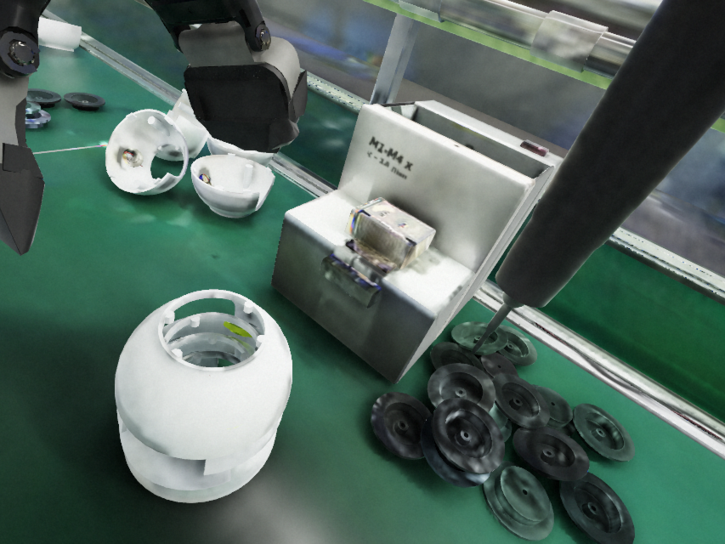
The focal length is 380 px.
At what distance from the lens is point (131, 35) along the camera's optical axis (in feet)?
2.449

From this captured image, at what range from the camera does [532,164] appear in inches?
11.21

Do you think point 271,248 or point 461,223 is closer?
point 461,223

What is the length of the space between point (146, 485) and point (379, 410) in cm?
12.5

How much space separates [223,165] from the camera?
14.74 inches

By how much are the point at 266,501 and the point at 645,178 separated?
0.208 meters

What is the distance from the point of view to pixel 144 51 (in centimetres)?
68.8

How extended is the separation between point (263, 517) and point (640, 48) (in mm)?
236

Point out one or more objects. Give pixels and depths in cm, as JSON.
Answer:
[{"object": "empty housing", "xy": [133, 177], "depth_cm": 34.7}, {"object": "black cylinder", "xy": [705, 67], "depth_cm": 11.9}, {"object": "dark round disc", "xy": [484, 446], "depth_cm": 21.9}, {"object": "screw feeder machine", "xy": [384, 280], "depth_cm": 22.9}]

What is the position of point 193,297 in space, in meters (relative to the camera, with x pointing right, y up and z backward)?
(-0.074, -0.011, -0.162)

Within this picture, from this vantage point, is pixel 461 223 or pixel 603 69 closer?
pixel 461 223

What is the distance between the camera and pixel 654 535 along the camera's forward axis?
0.776 ft

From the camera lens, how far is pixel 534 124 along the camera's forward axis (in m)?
1.199

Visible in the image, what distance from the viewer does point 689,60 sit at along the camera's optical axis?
0.395ft

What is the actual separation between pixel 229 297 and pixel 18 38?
0.110m

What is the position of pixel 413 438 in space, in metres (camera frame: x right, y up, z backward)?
(0.029, -0.100, -0.232)

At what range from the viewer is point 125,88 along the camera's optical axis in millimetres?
517

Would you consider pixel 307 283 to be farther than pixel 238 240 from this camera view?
No
